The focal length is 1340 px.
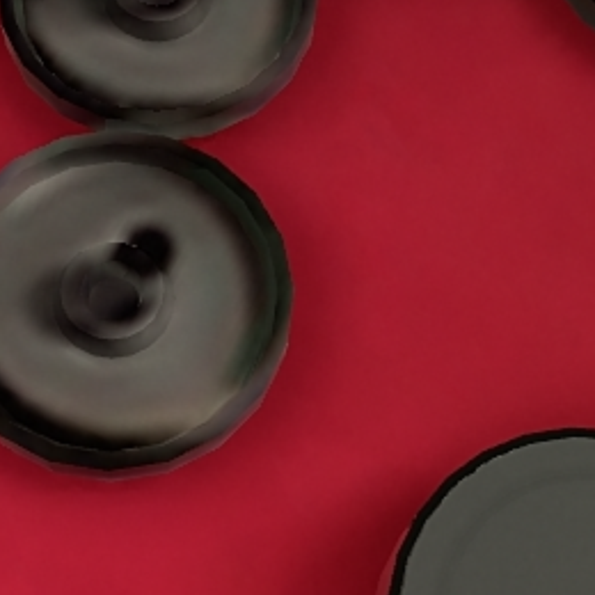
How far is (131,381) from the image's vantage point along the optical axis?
127 mm

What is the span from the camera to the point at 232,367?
0.13 meters

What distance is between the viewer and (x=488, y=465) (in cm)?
11.5

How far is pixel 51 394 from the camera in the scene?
4.96 inches

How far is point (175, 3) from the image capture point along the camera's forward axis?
13.9 cm

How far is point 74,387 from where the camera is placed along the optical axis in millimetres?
126
